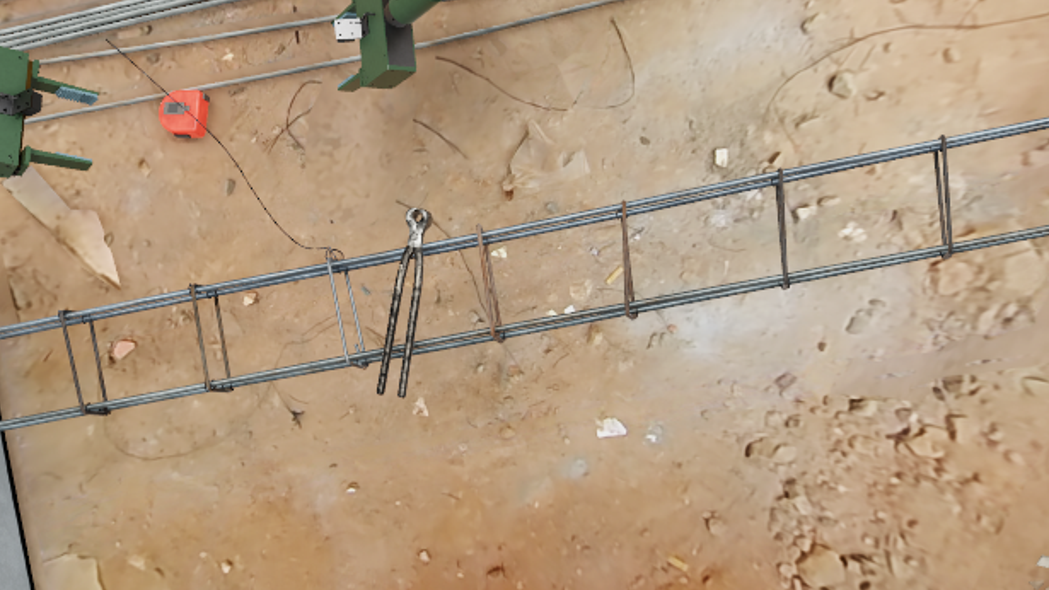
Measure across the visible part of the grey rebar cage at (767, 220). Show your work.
True span ~ 14.5 cm
Edges: (758, 174), (780, 286)
Span in the image = sqrt((780 - 758)**2 + (286 - 174)**2) = 114 px
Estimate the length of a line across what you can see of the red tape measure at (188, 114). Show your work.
True span ~ 7.4 cm
Edges: (158, 114), (208, 114)
Span in the image = 208 - 158 = 50 px
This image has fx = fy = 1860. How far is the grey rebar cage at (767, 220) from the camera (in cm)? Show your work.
Distance = focal length * true span / span in the image = 1860 * 14.5 / 114 = 236.6 cm
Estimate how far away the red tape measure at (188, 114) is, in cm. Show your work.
Distance = focal length * true span / span in the image = 1860 * 7.4 / 50 = 275.3 cm
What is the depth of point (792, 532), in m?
2.49
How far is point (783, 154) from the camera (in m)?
2.57
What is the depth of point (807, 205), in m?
2.56
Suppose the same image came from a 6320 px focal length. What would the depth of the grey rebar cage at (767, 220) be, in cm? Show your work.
Distance = focal length * true span / span in the image = 6320 * 14.5 / 114 = 803.9 cm
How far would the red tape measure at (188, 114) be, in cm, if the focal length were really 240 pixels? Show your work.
Distance = focal length * true span / span in the image = 240 * 7.4 / 50 = 35.5 cm
